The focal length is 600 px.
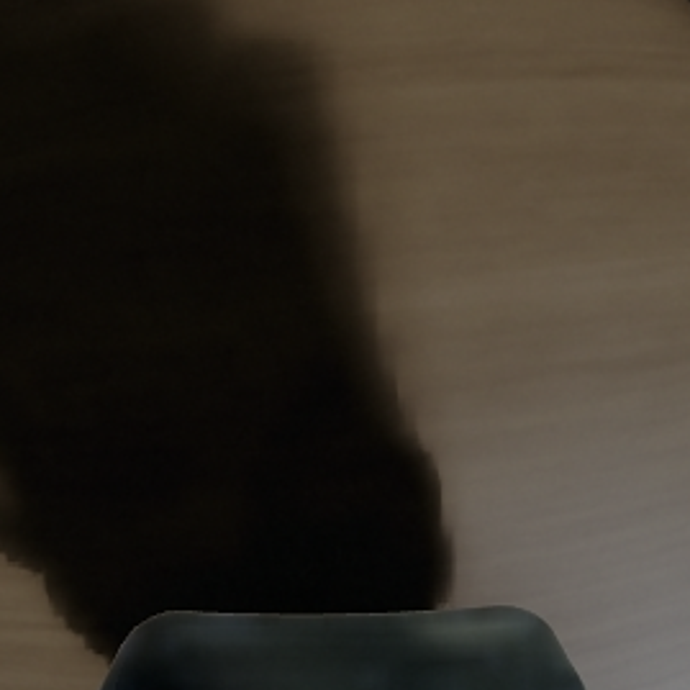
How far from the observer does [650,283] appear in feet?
0.310

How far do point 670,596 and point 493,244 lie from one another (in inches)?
3.21

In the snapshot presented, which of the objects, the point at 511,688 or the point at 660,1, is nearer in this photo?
the point at 511,688

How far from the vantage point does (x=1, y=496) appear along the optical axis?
0.318ft

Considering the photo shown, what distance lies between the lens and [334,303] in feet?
0.307

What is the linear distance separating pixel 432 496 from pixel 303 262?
44 mm

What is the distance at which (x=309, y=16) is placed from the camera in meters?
0.087

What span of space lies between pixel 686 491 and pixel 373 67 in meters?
0.095

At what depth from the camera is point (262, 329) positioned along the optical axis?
94 millimetres

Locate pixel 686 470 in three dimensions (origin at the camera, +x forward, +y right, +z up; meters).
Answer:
(0.100, 0.065, -0.024)

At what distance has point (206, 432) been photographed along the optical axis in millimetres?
96

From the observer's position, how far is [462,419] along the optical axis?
3.81 inches

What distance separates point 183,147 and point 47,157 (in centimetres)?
2.4

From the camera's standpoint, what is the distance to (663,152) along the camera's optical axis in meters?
0.091

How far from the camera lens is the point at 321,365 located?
9.5 centimetres

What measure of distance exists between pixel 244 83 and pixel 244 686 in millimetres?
86

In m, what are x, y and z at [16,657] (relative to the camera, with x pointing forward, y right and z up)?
(0.102, -0.070, -0.067)

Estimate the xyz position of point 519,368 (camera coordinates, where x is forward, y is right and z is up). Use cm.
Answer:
(9.6, 2.9, -0.4)

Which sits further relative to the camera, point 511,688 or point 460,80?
point 460,80

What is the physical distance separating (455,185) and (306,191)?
0.92 inches
